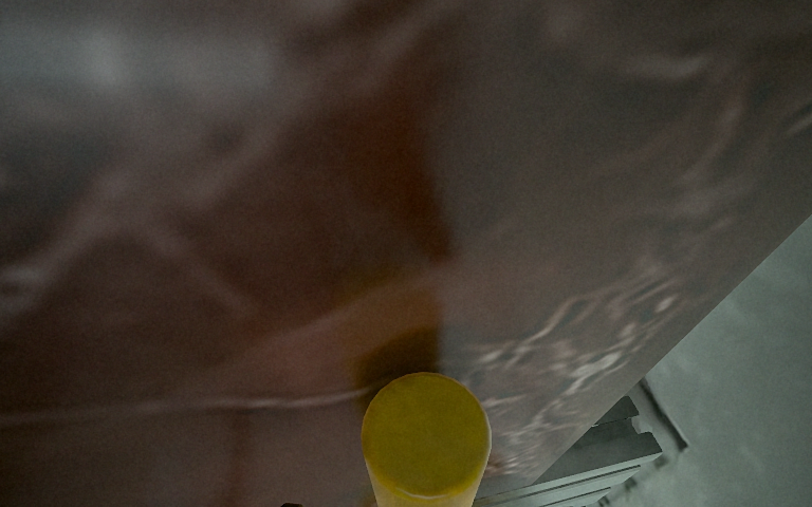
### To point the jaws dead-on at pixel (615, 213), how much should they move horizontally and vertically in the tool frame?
3.0 cm to the right, 6.0 cm up

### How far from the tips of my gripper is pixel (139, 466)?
5.9 cm

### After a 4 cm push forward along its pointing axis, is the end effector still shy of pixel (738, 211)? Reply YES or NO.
NO

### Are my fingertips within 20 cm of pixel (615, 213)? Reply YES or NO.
YES

